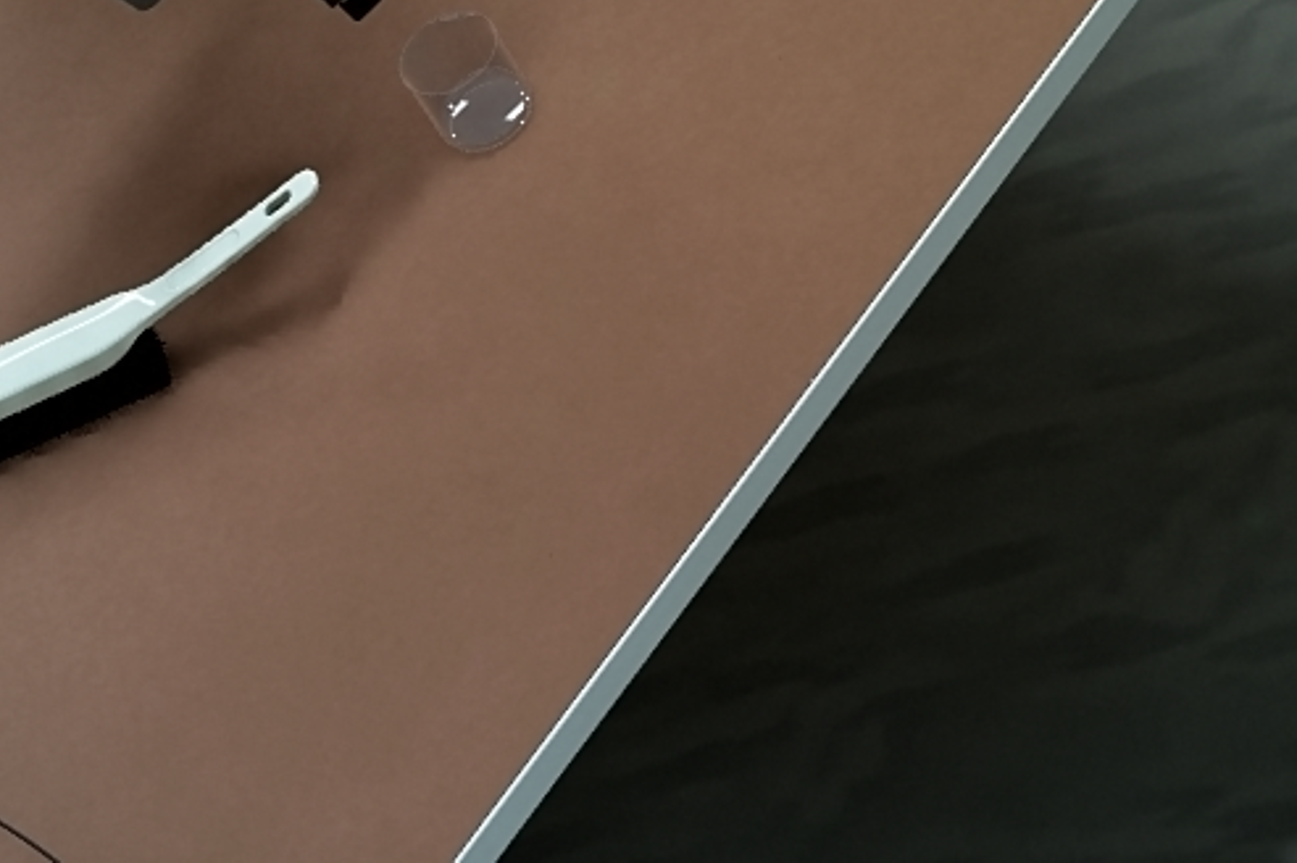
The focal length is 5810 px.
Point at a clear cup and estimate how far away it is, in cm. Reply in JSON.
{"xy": [477, 74], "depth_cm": 335.6}
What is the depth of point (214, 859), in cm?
316.3
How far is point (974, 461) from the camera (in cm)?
401.1
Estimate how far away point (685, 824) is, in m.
3.924
